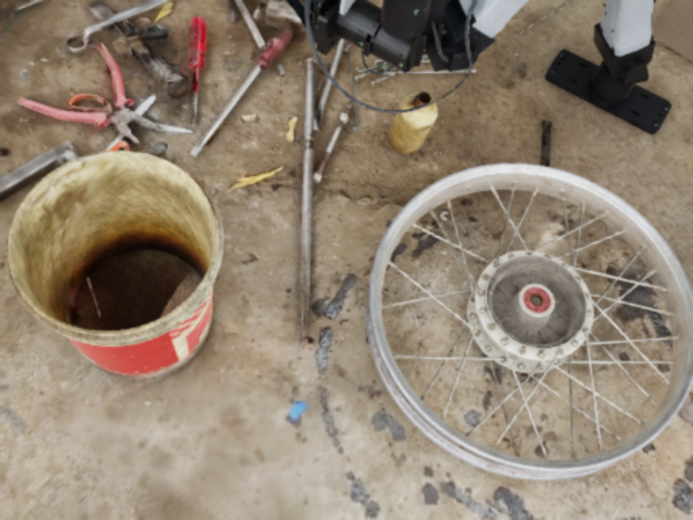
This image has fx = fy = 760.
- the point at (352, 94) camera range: 121.0 centimetres
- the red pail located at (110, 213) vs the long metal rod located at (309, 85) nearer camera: the red pail
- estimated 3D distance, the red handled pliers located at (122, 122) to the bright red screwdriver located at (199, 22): 21.5 centimetres
